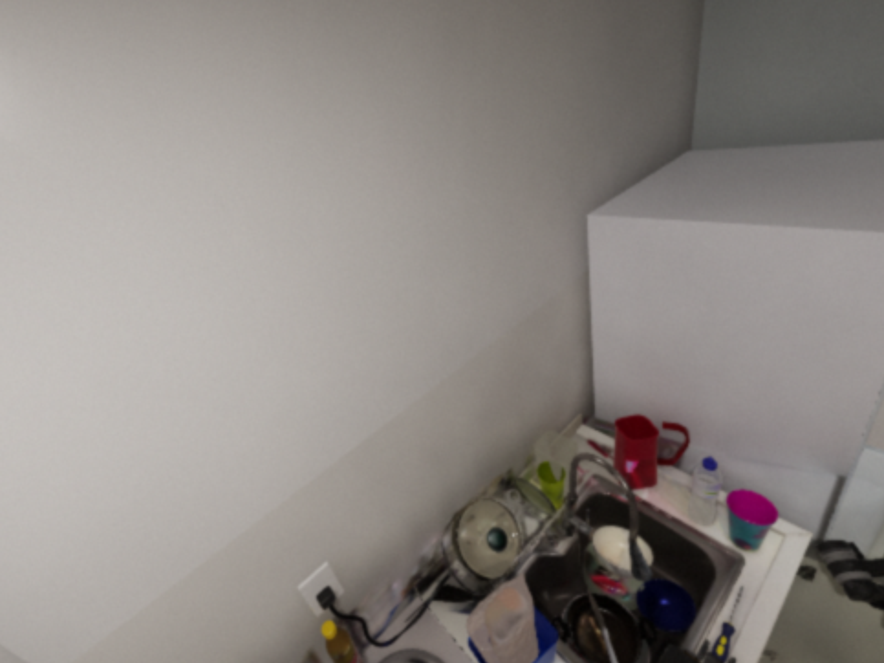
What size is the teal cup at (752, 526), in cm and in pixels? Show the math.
Actual span ~ 15.2 cm
Edge pixels: (752, 490), (752, 552)
Apparent span = 552 - 490 = 62 px
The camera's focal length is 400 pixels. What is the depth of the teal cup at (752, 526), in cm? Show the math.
Distance from the camera = focal length * actual span / apparent span = 400 * 15.2 / 62 = 98.1 cm
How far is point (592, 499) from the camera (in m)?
1.257
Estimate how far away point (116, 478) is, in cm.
58.1
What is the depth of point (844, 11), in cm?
106.9
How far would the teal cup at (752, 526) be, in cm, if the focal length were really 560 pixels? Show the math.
Distance from the camera = focal length * actual span / apparent span = 560 * 15.2 / 62 = 137.3 cm
